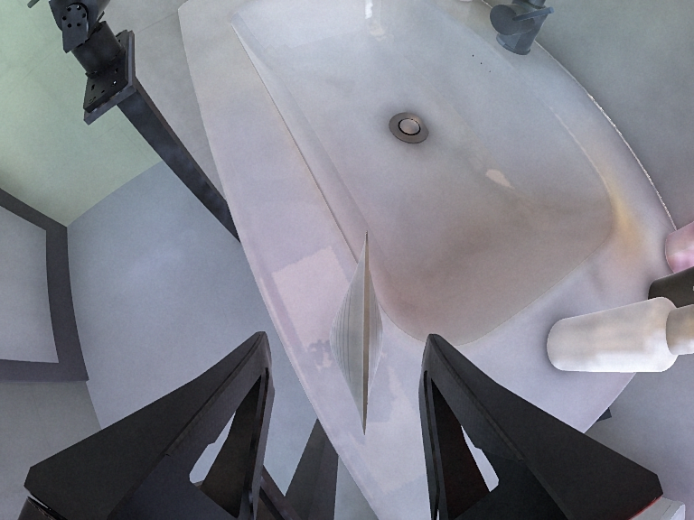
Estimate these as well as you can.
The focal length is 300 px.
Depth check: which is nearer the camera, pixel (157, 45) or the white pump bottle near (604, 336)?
white pump bottle near (604, 336)
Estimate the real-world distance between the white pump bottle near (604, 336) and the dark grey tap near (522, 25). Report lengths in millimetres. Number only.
340
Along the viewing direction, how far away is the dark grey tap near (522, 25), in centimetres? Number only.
23.1
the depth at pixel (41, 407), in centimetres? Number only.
52.9
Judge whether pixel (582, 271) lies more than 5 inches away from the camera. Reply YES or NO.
YES
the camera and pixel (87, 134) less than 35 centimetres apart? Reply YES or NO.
NO
